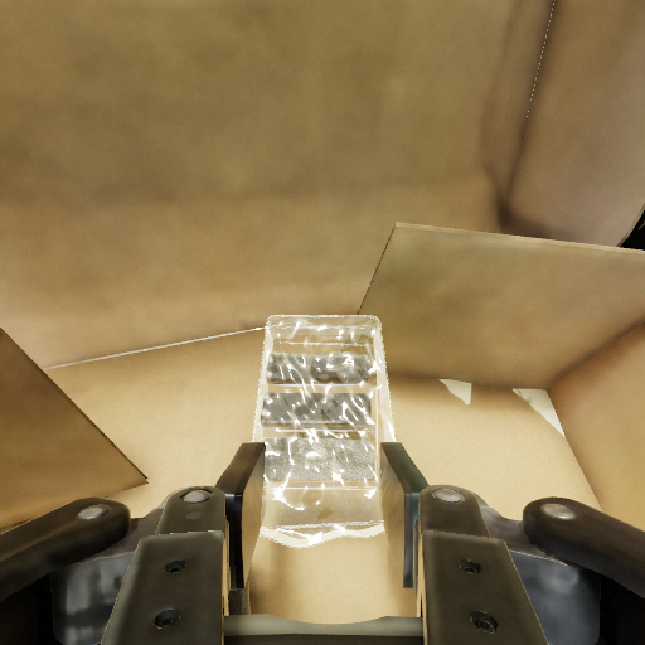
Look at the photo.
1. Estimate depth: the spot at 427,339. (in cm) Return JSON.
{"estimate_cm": 16.2}
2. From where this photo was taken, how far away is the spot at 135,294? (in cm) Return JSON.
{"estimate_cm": 17.4}
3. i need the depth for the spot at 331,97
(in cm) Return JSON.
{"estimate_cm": 15.5}
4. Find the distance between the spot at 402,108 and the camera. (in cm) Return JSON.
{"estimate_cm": 16.3}
